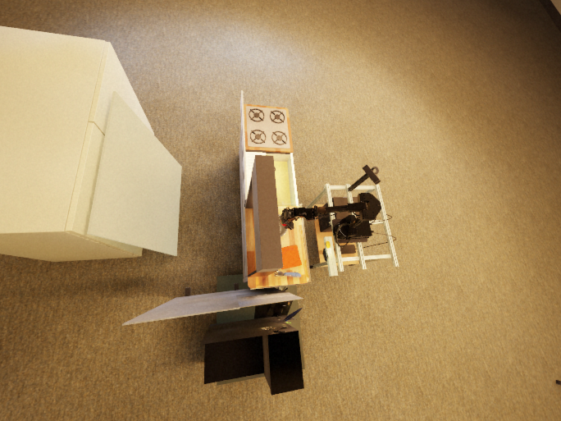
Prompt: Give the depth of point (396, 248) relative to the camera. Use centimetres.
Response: 184 cm

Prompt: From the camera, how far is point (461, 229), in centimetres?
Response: 205 cm

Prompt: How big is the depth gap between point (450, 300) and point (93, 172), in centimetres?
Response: 90 cm

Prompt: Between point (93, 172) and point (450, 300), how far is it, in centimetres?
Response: 244 cm

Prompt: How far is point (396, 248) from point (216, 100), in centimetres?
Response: 195 cm

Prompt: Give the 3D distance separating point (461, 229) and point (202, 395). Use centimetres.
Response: 239 cm

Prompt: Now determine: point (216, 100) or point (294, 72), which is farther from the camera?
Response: point (294, 72)

